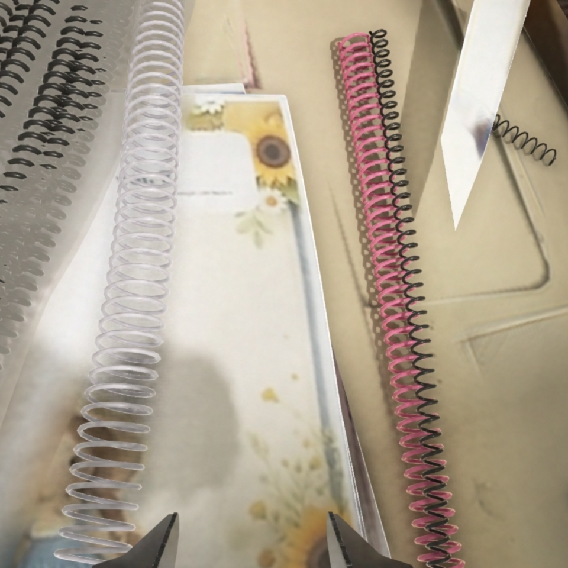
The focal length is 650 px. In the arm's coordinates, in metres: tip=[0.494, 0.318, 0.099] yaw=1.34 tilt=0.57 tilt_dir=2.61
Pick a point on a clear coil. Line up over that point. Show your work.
Clear coil: at (108, 522)
Spot straight below the gripper: (220, 528)
Gap right in the image ≈ -0.037 m
Gap up in the image ≈ 0.001 m
Image right, in the arm's axes = (cos(yaw), sin(yaw)) = (cos(1.34), sin(1.34)) = (0.229, 0.973)
Image up, in the arm's axes = (-sin(yaw), cos(yaw)) = (-0.973, 0.229)
Move = gap right · image right + gap up · image up = -0.037 · (0.229, 0.973) + 0.001 · (-0.973, 0.229) = (-0.009, -0.036) m
Target = tip + move = (0.494, 0.318) + (-0.009, -0.036) = (0.485, 0.282) m
Distance to move = √((-0.009)² + (-0.036)²) = 0.037 m
Lined up to begin with (within 0.02 m)? 0.037 ≥ 0.02, so no
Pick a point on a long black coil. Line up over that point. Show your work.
Long black coil: at (435, 433)
Spot straight below the gripper: (220, 528)
Gap right in the image ≈ 0.078 m
Gap up in the image ≈ 0.033 m
Image right, in the arm's axes = (cos(yaw), sin(yaw)) = (cos(1.34), sin(1.34)) = (0.229, 0.973)
Image up, in the arm's axes = (-sin(yaw), cos(yaw)) = (-0.973, 0.229)
Move = gap right · image right + gap up · image up = 0.078 · (0.229, 0.973) + 0.033 · (-0.973, 0.229) = (-0.014, 0.083) m
Target = tip + move = (0.494, 0.318) + (-0.014, 0.083) = (0.480, 0.401) m
Distance to move = √((-0.014)² + 0.083²) = 0.084 m
Lined up to begin with (within 0.02 m)? 0.084 ≥ 0.02, so no
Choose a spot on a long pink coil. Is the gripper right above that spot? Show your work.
Long pink coil: at (372, 117)
Spot straight below the gripper: (220, 528)
Gap right in the image ≈ 0.067 m
Gap up in the image ≈ 0.177 m
Image right, in the arm's axes = (cos(yaw), sin(yaw)) = (cos(1.34), sin(1.34)) = (0.229, 0.973)
Image up, in the arm's axes = (-sin(yaw), cos(yaw)) = (-0.973, 0.229)
Move = gap right · image right + gap up · image up = 0.067 · (0.229, 0.973) + 0.177 · (-0.973, 0.229) = (-0.157, 0.106) m
Target = tip + move = (0.494, 0.318) + (-0.157, 0.106) = (0.337, 0.424) m
Distance to move = √((-0.157)² + 0.106²) = 0.189 m
Lined up (within 0.02 m)? 0.189 ≥ 0.02, so no
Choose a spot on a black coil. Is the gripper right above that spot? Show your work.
Black coil: at (500, 123)
Spot straight below the gripper: (220, 528)
Gap right in the image ≈ 0.141 m
Gap up in the image ≈ 0.191 m
Image right, in the arm's axes = (cos(yaw), sin(yaw)) = (cos(1.34), sin(1.34)) = (0.229, 0.973)
Image up, in the arm's axes = (-sin(yaw), cos(yaw)) = (-0.973, 0.229)
Move = gap right · image right + gap up · image up = 0.141 · (0.229, 0.973) + 0.191 · (-0.973, 0.229) = (-0.154, 0.181) m
Target = tip + move = (0.494, 0.318) + (-0.154, 0.181) = (0.340, 0.499) m
Distance to move = √((-0.154)² + 0.181²) = 0.238 m
Lined up (within 0.02 m)? 0.238 ≥ 0.02, so no
